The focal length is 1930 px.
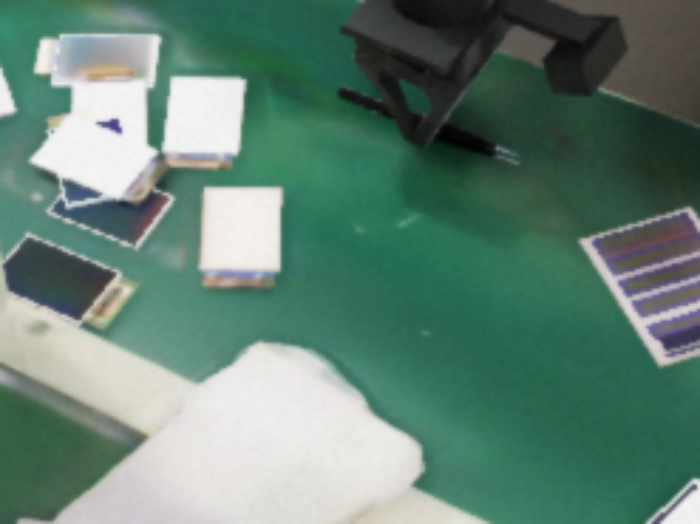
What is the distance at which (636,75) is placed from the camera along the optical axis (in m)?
2.290

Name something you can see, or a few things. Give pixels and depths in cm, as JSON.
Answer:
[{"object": "white panel", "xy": [191, 134], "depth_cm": 117.2}]

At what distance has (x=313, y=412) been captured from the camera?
1.024m

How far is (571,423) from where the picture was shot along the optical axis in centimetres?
104.3

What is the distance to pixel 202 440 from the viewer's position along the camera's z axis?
3.288ft

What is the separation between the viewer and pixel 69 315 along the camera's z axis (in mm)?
1074

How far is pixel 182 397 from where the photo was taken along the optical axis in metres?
1.044
